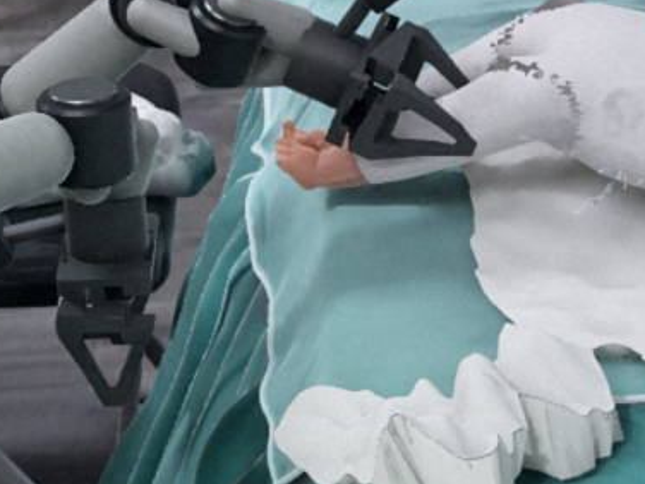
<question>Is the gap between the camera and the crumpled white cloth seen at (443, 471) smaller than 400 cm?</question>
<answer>yes</answer>
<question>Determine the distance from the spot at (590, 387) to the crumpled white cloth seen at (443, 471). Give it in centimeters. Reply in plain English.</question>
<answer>Roughly 16 cm in a straight line.</answer>
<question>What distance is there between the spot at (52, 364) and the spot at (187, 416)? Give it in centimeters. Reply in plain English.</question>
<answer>Close to 82 cm.</answer>
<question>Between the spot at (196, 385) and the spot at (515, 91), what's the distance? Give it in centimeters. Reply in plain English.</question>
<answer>~52 cm</answer>
